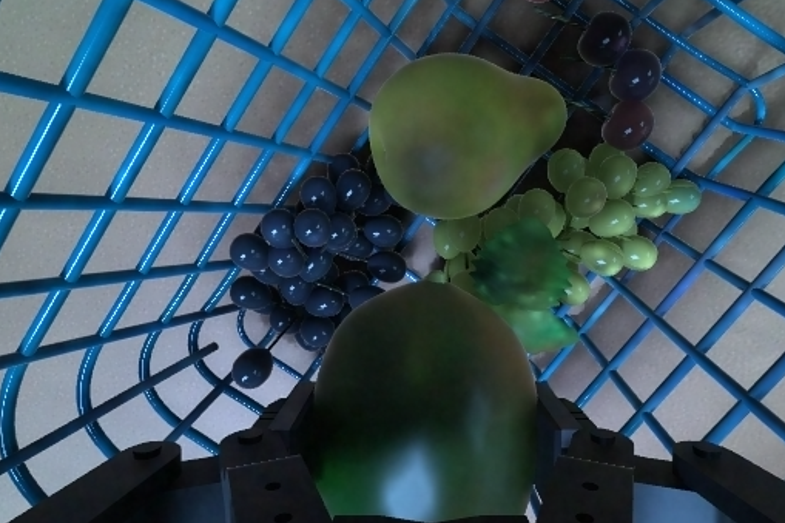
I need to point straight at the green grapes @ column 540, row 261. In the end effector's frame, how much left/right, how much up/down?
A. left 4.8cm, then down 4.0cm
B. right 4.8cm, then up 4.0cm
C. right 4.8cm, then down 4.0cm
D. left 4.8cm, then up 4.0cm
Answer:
B
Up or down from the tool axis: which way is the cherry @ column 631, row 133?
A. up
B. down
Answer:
A
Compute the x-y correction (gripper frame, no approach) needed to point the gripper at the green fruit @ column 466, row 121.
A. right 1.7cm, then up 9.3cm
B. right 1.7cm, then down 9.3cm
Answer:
A
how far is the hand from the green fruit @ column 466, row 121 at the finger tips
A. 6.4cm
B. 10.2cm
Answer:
B
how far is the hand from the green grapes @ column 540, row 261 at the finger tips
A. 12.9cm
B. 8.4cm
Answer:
B
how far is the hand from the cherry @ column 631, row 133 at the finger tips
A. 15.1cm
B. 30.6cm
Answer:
A
